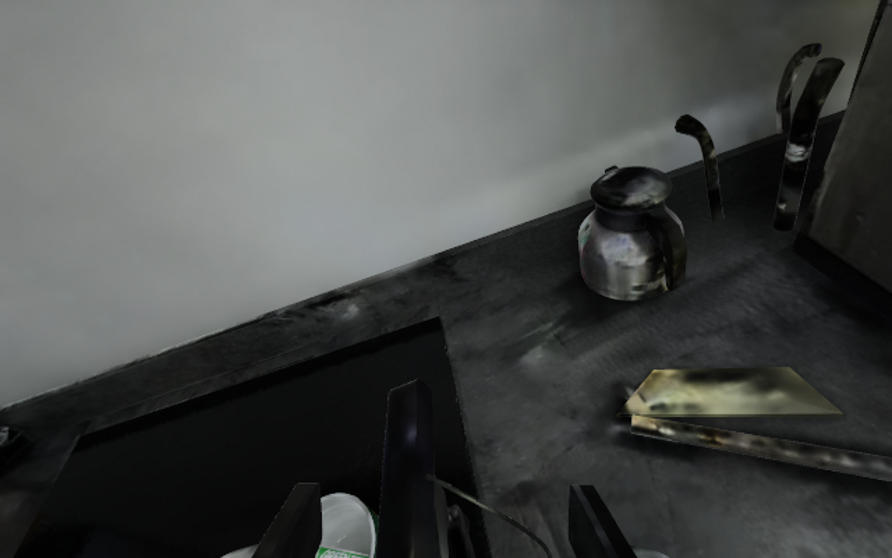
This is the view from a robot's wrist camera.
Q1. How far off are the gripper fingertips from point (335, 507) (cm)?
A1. 43

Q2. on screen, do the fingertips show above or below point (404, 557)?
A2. above

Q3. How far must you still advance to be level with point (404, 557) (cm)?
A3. 11

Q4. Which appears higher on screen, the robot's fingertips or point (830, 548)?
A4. the robot's fingertips

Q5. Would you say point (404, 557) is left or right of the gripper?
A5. left

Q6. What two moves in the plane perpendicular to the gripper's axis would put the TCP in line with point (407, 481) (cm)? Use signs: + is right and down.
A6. -3, +10

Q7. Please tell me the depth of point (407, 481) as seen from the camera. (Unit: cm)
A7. 31

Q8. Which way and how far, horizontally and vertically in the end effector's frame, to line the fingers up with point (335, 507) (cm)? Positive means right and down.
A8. -14, +25

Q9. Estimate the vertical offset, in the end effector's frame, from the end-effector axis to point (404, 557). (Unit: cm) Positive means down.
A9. +13

